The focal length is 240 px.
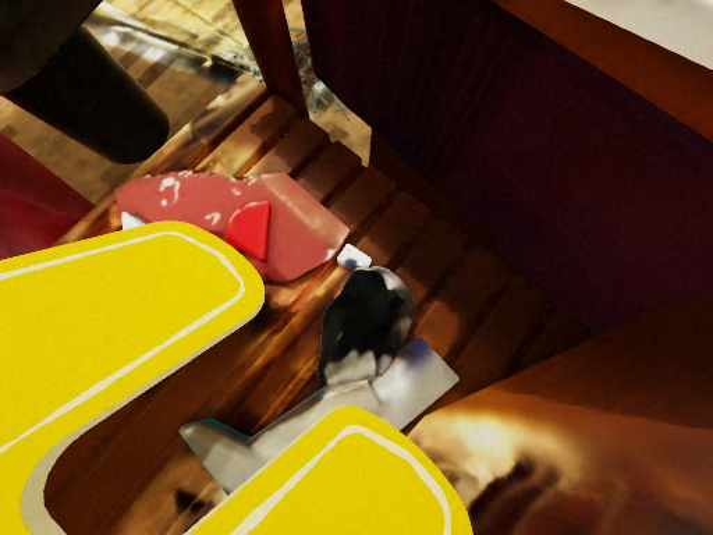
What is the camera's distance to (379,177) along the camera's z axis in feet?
1.077

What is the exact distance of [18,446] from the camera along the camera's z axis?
5.16 inches

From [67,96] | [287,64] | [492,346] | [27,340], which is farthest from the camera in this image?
[67,96]

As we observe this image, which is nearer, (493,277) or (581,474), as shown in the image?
(581,474)

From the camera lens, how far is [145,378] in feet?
0.539

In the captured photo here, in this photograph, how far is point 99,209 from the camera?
0.320 m

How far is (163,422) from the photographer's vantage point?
0.271 meters

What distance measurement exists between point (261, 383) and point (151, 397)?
142mm

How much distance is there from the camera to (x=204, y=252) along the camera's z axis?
0.767ft

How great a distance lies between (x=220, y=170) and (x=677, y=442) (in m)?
0.495

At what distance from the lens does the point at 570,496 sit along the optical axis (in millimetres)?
158

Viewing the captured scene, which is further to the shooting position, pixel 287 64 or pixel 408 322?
pixel 287 64

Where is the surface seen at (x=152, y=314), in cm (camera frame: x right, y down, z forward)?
(-16.3, 3.7, 18.9)

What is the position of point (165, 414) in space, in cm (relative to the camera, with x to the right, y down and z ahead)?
(-22.1, 16.9, 27.2)

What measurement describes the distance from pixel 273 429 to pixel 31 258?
0.258 m

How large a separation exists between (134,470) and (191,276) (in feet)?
0.789

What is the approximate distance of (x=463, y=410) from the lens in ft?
0.748
